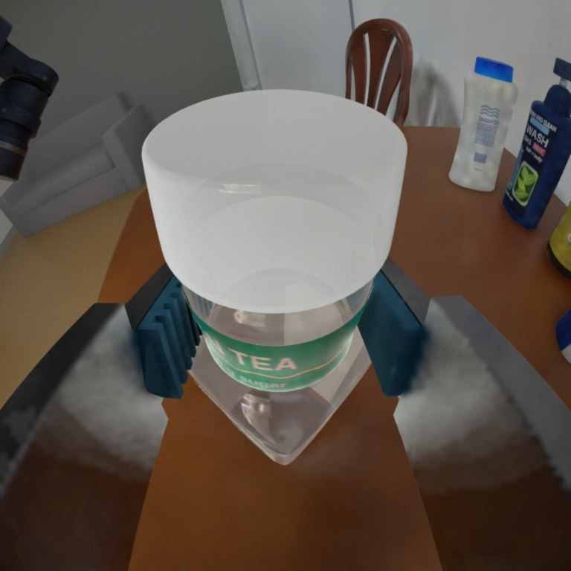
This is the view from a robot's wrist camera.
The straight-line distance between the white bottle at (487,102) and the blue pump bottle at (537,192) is 136 mm.
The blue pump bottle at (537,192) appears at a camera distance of 260 mm.
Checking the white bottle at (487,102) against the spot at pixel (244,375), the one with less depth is the spot at pixel (244,375).
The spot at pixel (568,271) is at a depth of 239 mm.
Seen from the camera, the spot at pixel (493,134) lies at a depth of 288 mm.
